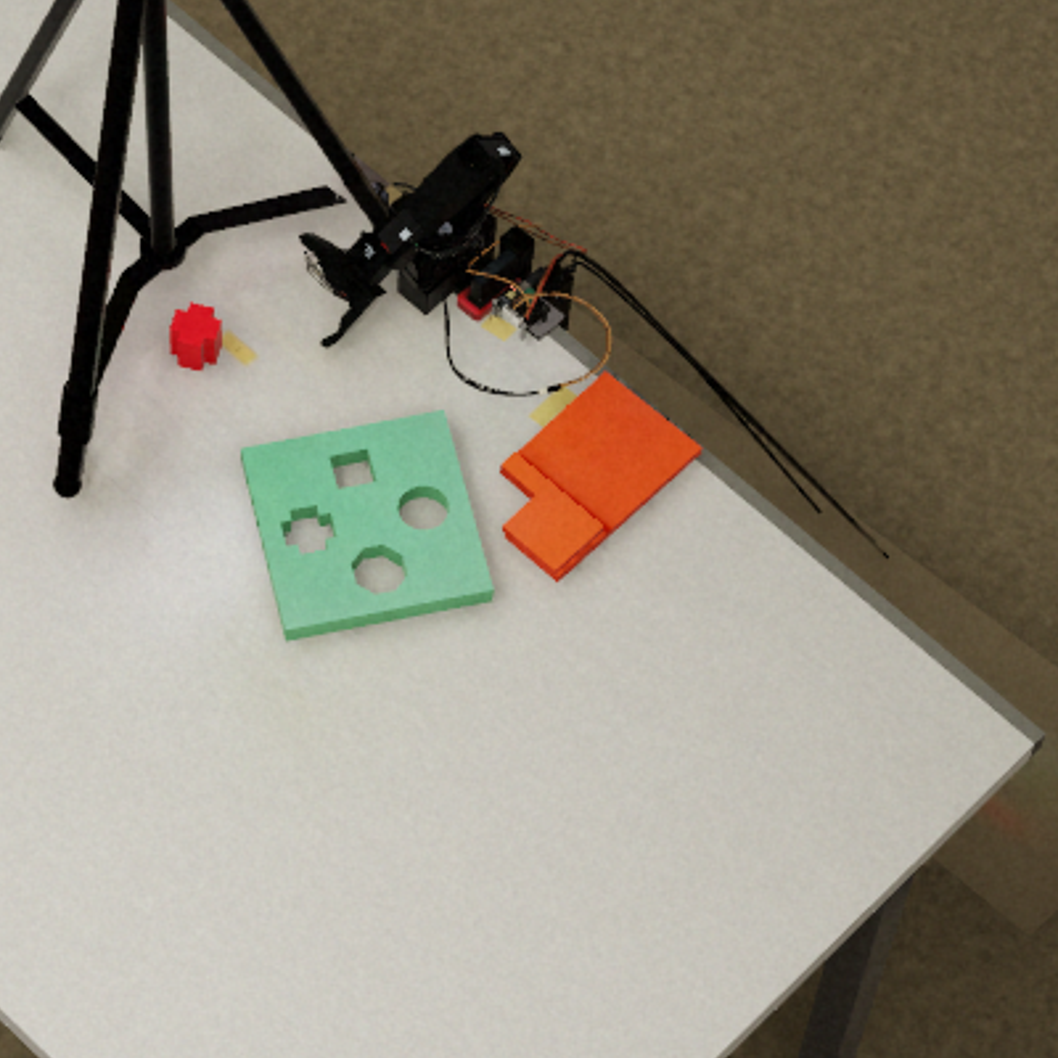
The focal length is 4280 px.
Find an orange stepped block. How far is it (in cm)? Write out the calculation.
Pixel: (569, 514)
Endpoints: (544, 428), (626, 519)
Size in pixels = √((626 − 544)² + (519 − 428)²) = 122 px
Actual size ≈ 10.6 cm
Distance = focal length × actual size ÷ size in pixels = 4280 × 10.6 ÷ 122 = 371.9 cm
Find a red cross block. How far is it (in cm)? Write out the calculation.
Pixel: (199, 342)
Endpoints: (195, 304), (195, 370)
Size in pixels = 370 − 304 = 66 px
Actual size ≈ 5.6 cm
Distance = focal length × actual size ÷ size in pixels = 4280 × 5.6 ÷ 66 = 363.2 cm
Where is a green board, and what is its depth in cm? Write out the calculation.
Pixel: (435, 572)
Endpoints: (262, 545), (470, 504)
Size in pixels = √((470 − 262)² + (545 − 504)²) = 212 px
Actual size ≈ 17.4 cm
Distance = focal length × actual size ÷ size in pixels = 4280 × 17.4 ÷ 212 = 351.3 cm
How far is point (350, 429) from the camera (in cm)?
353.7
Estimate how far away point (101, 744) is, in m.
3.42
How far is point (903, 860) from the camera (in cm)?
337.3
